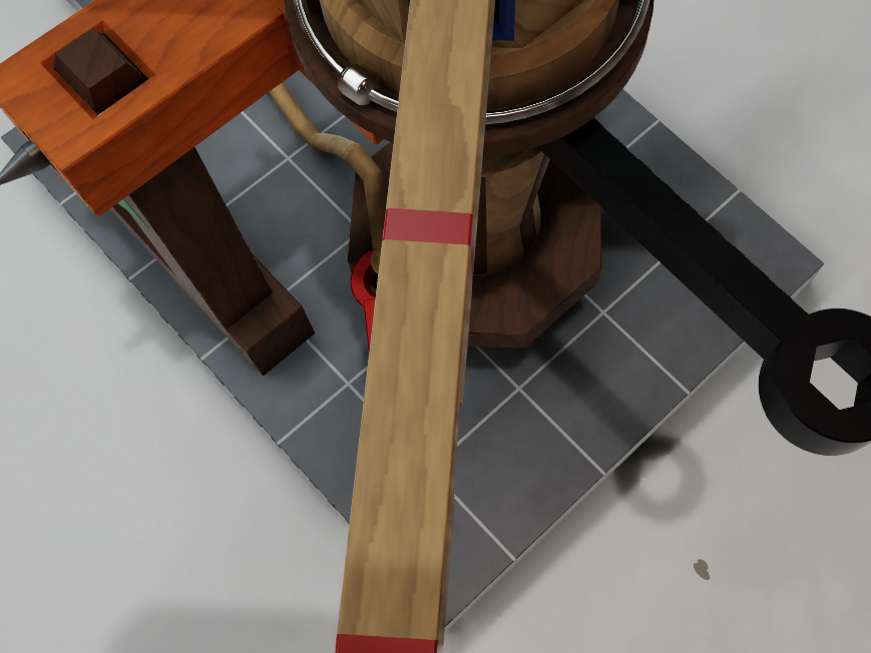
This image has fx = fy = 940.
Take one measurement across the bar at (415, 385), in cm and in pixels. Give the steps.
Actual size: about 1.1 cm
Edges: (365, 381), (463, 389)
Apparent size = sqrt((463 - 365)^2 + (389 - 381)^2) = 98 px
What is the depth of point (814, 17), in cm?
30.6
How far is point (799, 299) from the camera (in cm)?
27.4
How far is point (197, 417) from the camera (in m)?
0.259
